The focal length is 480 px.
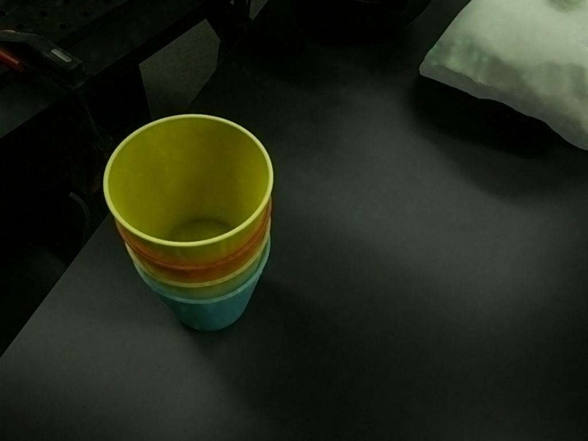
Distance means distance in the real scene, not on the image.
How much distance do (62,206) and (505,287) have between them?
992mm

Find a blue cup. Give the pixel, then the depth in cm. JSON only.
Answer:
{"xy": [223, 307], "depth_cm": 27.5}

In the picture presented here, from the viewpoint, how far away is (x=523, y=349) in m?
0.34

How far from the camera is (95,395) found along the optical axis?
0.30m

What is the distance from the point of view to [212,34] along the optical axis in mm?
1604

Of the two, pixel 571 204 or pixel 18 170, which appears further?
pixel 18 170

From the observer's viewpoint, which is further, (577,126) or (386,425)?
(577,126)

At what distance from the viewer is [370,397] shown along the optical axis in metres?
0.32

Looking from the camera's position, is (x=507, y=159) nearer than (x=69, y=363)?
No

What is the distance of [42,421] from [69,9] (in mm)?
362

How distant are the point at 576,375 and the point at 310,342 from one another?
0.19m

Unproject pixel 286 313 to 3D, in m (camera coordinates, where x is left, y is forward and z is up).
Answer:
(0.005, 0.344, -0.067)

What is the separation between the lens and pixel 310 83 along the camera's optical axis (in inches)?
18.49

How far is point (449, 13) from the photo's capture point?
0.55m

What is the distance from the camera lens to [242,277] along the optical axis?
255mm

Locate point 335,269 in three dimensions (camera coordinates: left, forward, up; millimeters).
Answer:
(-31, 365, -37)

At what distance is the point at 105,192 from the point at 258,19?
0.37 m

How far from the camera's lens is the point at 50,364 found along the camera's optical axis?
0.31 meters
